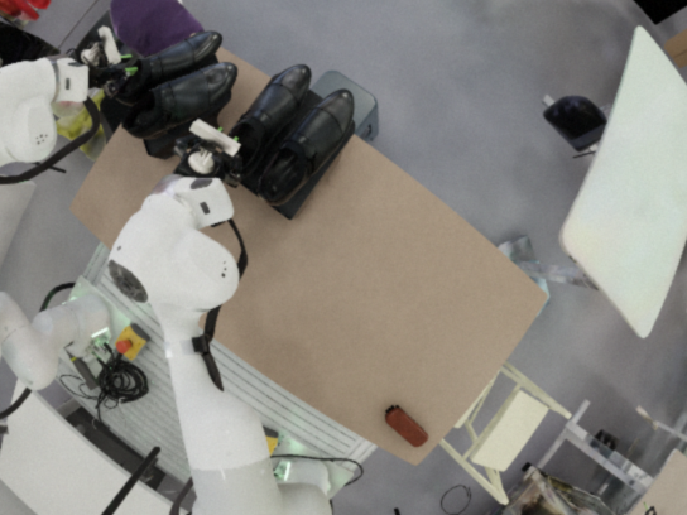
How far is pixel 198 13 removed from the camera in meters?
1.559

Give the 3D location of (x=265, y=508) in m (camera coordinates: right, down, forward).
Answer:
(-0.092, 0.316, 0.359)

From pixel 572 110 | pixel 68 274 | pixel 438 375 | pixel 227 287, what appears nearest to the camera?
pixel 227 287

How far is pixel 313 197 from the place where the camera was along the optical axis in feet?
2.625

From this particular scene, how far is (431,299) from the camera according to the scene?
2.736 feet

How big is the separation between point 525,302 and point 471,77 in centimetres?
140.5

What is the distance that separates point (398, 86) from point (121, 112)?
133.4cm

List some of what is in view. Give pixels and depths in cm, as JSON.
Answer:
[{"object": "emergency stop", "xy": [135, 341], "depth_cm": 86.3}, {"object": "cream furniture", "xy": [504, 448], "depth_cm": 113.2}, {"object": "shoe brush", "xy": [414, 439], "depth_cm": 81.4}, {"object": "black shoe", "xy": [179, 110], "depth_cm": 62.3}]

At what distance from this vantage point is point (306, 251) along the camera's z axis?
80.6cm

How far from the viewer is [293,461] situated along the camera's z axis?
93.1 centimetres

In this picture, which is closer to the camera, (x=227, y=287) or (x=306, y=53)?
(x=227, y=287)

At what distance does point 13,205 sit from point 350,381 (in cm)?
212.8

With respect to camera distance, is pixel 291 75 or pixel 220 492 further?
pixel 291 75

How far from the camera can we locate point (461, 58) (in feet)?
5.513

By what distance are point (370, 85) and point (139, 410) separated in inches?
68.97

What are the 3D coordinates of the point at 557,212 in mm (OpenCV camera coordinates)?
(1235, -243, 1770)

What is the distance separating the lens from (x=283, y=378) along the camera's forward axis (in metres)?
0.821

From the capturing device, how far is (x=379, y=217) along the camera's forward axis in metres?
0.813
